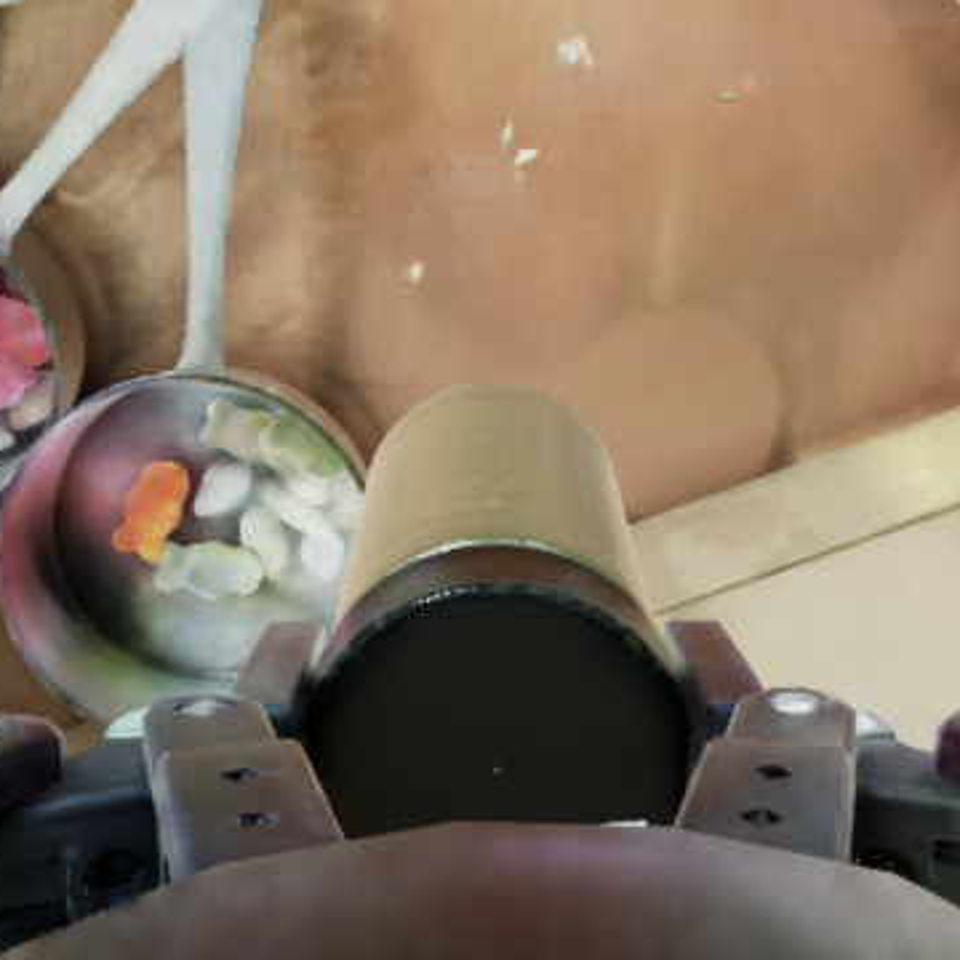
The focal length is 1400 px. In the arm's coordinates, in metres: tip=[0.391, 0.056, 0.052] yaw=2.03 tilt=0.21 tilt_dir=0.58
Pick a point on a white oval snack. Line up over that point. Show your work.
White oval snack: pixel (276, 556)
Going straight down, the gripper lands at: (486, 517)
Error right in the image ≈ -0.049 m
Error up in the image ≈ -0.046 m
Image right, in the arm's axes = (cos(yaw), sin(yaw)) = (cos(2.03), sin(2.03)) = (-0.443, 0.896)
Image up, in the arm's axes = (-sin(yaw), cos(yaw)) = (-0.896, -0.443)
Move = error right · image right + error up · image up = -0.049 · (-0.443, 0.896) + (-0.046) · (-0.896, -0.443) = (0.063, -0.024) m
New position = tip + move = (0.391, 0.056) + (0.063, -0.024) = (0.454, 0.032) m
Distance to move = √(0.063² + (-0.024)²) = 0.067 m
Lined up before the move (within 0.02 m)? 0.067 ≥ 0.02, so no
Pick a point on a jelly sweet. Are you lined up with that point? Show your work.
Jelly sweet: pixel (201, 561)
Going straight down, the gripper lands at: (486, 517)
Error right in the image ≈ -0.067 m
Error up in the image ≈ -0.045 m
Image right, in the arm's axes = (cos(yaw), sin(yaw)) = (cos(2.03), sin(2.03)) = (-0.443, 0.896)
Image up, in the arm's axes = (-sin(yaw), cos(yaw)) = (-0.896, -0.443)
Move = error right · image right + error up · image up = -0.067 · (-0.443, 0.896) + (-0.045) · (-0.896, -0.443) = (0.070, -0.040) m
New position = tip + move = (0.391, 0.056) + (0.070, -0.040) = (0.461, 0.016) m
Distance to move = √(0.070² + (-0.040)²) = 0.081 m
Lined up (within 0.02 m)? 0.081 ≥ 0.02, so no
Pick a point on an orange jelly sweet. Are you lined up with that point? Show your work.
Orange jelly sweet: pixel (153, 513)
Going straight down, the gripper lands at: (486, 517)
Error right in the image ≈ -0.078 m
Error up in the image ≈ -0.033 m
Image right, in the arm's axes = (cos(yaw), sin(yaw)) = (cos(2.03), sin(2.03)) = (-0.443, 0.896)
Image up, in the arm's axes = (-sin(yaw), cos(yaw)) = (-0.896, -0.443)
Move = error right · image right + error up · image up = -0.078 · (-0.443, 0.896) + (-0.033) · (-0.896, -0.443) = (0.064, -0.055) m
New position = tip + move = (0.391, 0.056) + (0.064, -0.055) = (0.455, 0.001) m
Distance to move = √(0.064² + (-0.055)²) = 0.084 m
Lined up (within 0.02 m)? 0.084 ≥ 0.02, so no
